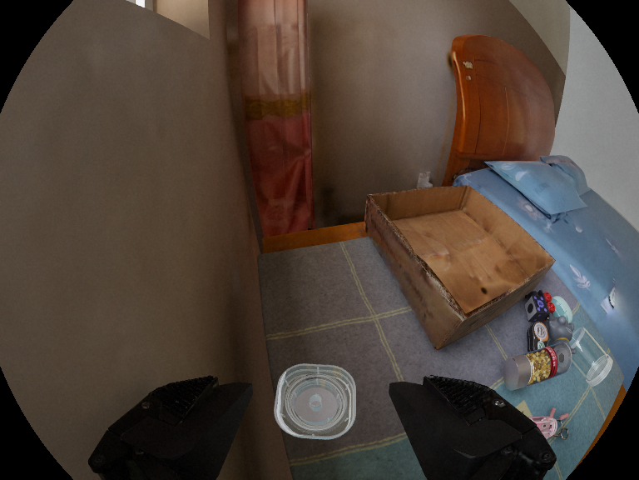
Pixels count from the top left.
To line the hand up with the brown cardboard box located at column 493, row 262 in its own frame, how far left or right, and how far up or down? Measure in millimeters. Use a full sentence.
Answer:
Move the gripper 297 millimeters to the right and 76 millimeters up.
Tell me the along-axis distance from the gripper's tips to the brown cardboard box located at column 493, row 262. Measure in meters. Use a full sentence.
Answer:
In the pointing direction, the distance still to close between the jaws and the brown cardboard box located at column 493, row 262 is 0.178 meters.
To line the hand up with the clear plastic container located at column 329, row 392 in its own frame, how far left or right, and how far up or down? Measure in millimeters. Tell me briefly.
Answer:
You'd move 8 millimeters to the right and 38 millimeters down.
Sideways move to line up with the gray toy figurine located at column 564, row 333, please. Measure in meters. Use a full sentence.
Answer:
For the fingers to line up with the gray toy figurine located at column 564, row 333, the hand should shift 0.343 meters to the right.
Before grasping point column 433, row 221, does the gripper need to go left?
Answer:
no
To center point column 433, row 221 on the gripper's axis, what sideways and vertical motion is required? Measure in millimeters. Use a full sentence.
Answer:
Move the gripper 218 millimeters to the right and 161 millimeters up.
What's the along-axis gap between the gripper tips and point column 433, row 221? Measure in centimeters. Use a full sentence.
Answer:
Projected onto the approach axis, the distance from the fingertips to point column 433, row 221 comes to 26.0 centimeters.
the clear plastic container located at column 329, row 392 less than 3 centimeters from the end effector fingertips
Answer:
no
